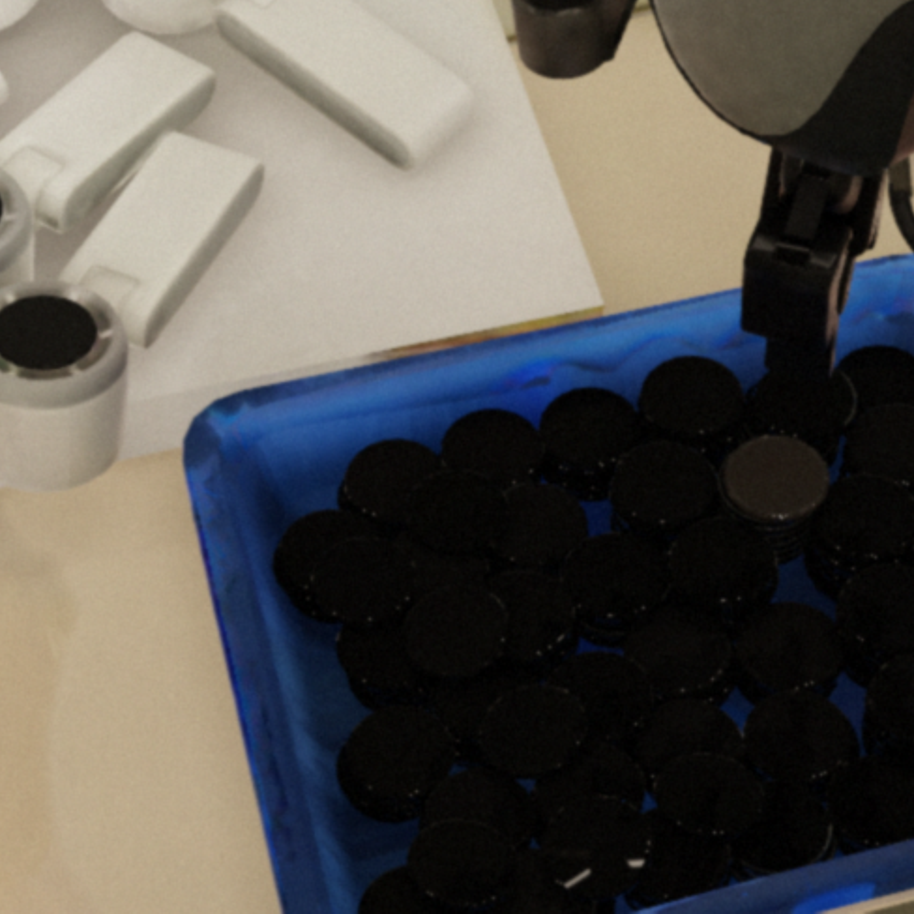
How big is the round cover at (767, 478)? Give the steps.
True span: about 3.7 cm
Endpoints: (722, 478), (829, 478)
Span in the image = 829 - 722 = 107 px
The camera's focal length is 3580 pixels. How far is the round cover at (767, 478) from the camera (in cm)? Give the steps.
Distance from the camera = focal length * true span / span in the image = 3580 * 3.7 / 107 = 123.8 cm
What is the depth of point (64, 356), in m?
1.22
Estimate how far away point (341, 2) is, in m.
1.36
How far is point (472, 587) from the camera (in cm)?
123.1
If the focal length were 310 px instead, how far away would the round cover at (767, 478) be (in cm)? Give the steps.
Distance from the camera = focal length * true span / span in the image = 310 * 3.7 / 107 = 10.7 cm
